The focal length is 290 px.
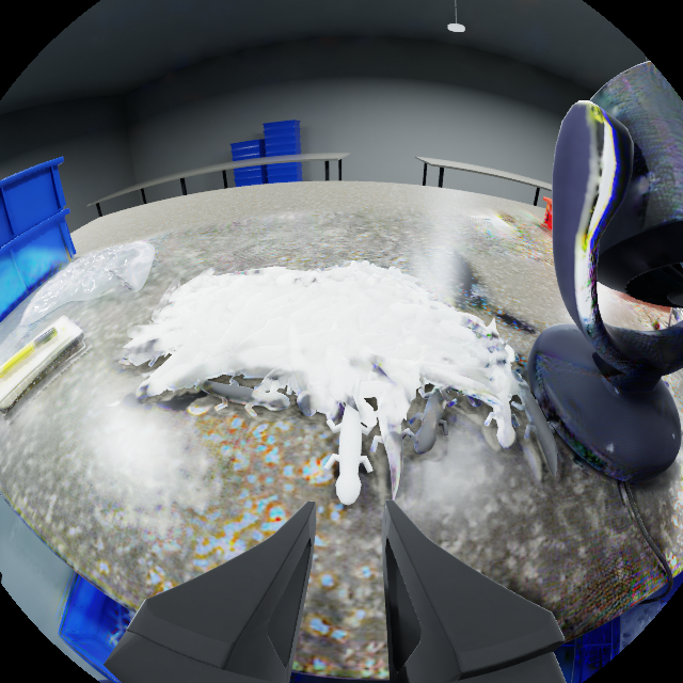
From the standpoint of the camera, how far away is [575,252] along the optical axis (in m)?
0.113

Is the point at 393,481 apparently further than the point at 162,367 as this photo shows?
No

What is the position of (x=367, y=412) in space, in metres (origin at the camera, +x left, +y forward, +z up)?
(-0.016, 0.177, -0.045)

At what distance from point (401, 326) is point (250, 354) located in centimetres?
12.0

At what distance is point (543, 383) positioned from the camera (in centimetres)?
18.1

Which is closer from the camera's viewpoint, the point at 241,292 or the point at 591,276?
the point at 591,276

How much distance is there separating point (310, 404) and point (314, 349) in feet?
0.144

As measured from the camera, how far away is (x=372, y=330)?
0.232 m

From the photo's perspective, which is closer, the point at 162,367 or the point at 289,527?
the point at 289,527

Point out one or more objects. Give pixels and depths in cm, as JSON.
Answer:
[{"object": "desk fan", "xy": [578, 367], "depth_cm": 17.5}, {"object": "blue crate", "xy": [50, 250], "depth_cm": 44.3}, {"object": "clear plastic bag", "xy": [93, 269], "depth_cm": 39.3}]

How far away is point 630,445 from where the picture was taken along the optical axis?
119 millimetres

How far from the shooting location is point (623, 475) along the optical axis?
4.58 inches

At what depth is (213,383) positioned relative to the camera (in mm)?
198

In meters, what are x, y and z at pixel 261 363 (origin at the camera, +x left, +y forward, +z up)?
(0.060, 0.213, -0.017)

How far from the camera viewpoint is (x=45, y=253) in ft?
1.401

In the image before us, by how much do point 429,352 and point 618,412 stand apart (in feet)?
0.534

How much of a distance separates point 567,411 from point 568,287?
0.286 ft

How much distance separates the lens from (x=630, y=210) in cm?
8.3
